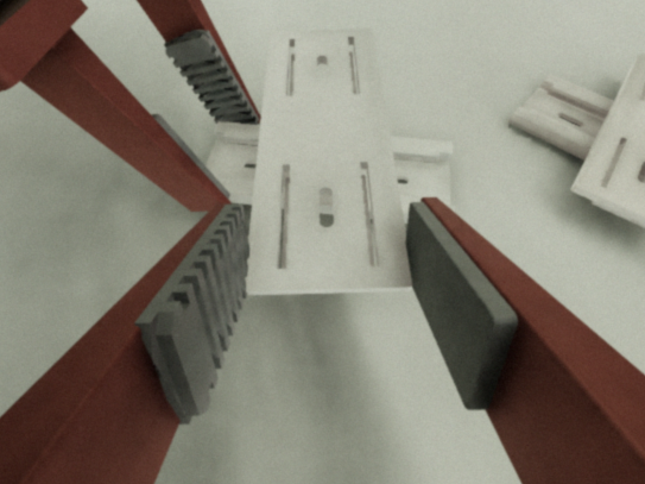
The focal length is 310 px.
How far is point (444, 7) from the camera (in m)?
0.216
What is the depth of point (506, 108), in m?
0.167
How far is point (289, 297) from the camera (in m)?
0.122
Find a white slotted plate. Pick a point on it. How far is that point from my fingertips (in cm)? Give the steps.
Where the fingertips would meet: pixel (327, 237), depth ~ 7.8 cm
White slotted plate: pixel (311, 133), depth ~ 9.6 cm
Forward = object depth - fingertip depth = 9.6 - 7.8 = 1.8 cm
Right of the fingertips ~ -0.4 cm
Down from the fingertips ~ -3.3 cm
Straight-line distance = sqrt(forward**2 + right**2 + down**2) = sqrt(1.8**2 + (-0.4)**2 + (-3.3)**2) = 3.8 cm
